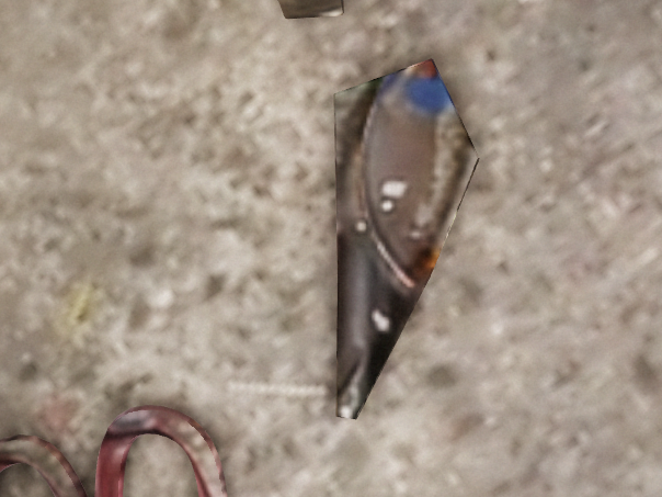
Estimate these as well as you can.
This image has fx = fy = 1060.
estimated 3D distance, the spot at pixel column 390, row 295 to the spot at pixel column 353, row 406 (centimetres): 3.9
distance camera to the spot at pixel column 353, row 406 (centimetres): 34.9
the spot at pixel column 201, row 458 range from camera (centimetres): 35.3
sensor-to-spot at pixel column 374, row 356 distance (centimetres): 34.7
